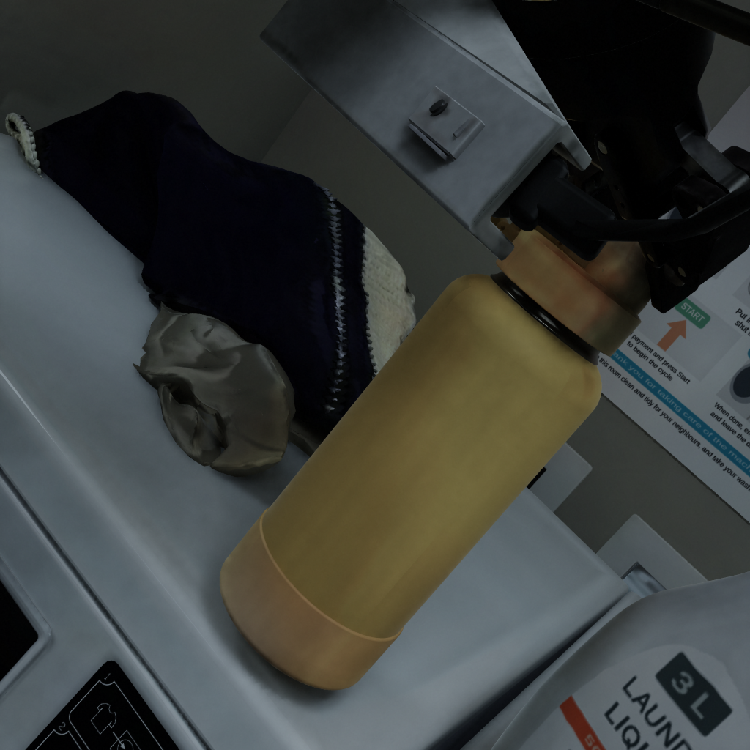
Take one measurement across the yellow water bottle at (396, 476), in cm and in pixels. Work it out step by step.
Physical size ≈ 8.8 cm
Edge pixels: (335, 426), (477, 542)
Apparent size = √((477 - 335)² + (542 - 426)²) = 183 px
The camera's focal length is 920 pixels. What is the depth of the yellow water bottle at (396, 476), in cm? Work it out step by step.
Distance = focal length × physical size / apparent size = 920 × 8.8 / 183 = 44.2 cm
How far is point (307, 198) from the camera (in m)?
0.81
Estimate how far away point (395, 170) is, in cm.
130.4
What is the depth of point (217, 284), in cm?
75.5
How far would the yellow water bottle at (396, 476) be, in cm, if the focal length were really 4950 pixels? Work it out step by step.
Distance = focal length × physical size / apparent size = 4950 × 8.8 / 183 = 238.0 cm
